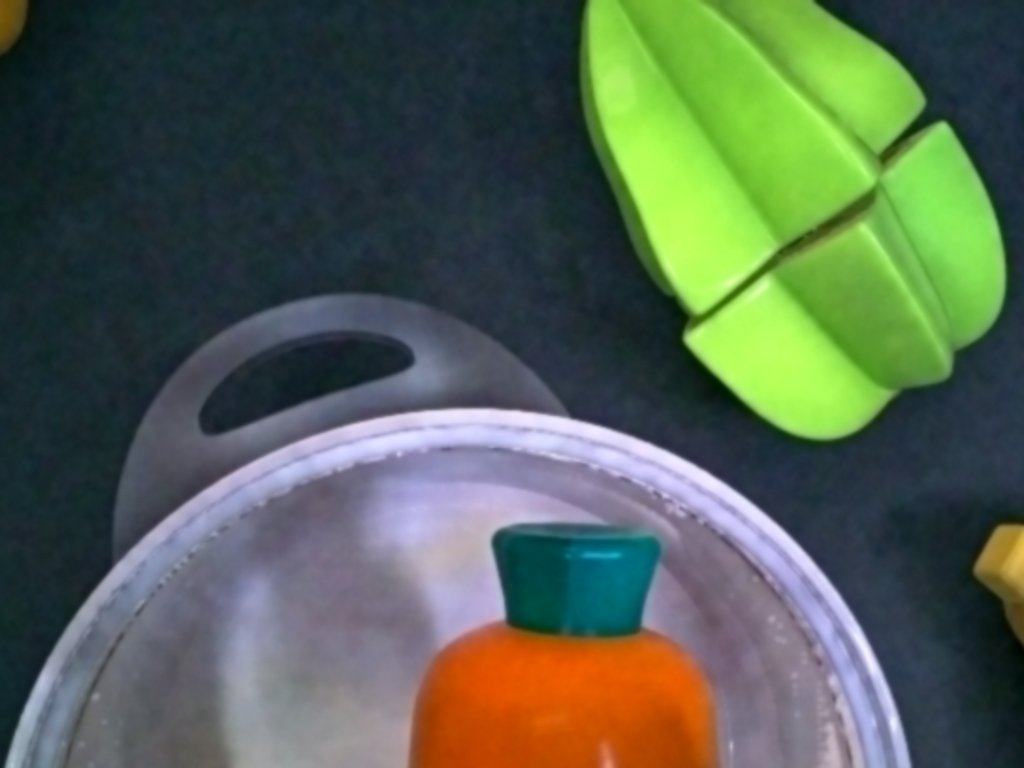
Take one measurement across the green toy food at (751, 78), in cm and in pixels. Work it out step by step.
Actual span ≈ 4.1 cm
Endpoints: (609, 184), (835, 17)
Span in the image = √((835 - 609)² + (184 - 17)²) = 281 px
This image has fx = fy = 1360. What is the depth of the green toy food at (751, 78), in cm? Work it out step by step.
Distance = focal length × actual span / span in the image = 1360 × 4.1 / 281 = 19.8 cm
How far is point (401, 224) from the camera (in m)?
0.219
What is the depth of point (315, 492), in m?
0.211
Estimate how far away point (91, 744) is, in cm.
18.8
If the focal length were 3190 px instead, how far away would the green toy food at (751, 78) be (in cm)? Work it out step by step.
Distance = focal length × actual span / span in the image = 3190 × 4.1 / 281 = 46.5 cm
